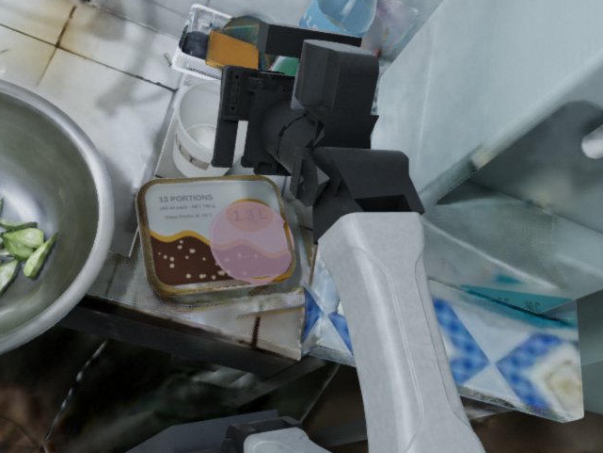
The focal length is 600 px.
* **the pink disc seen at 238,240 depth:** 800 millimeters
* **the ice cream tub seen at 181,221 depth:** 783 millimeters
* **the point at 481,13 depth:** 683 millimeters
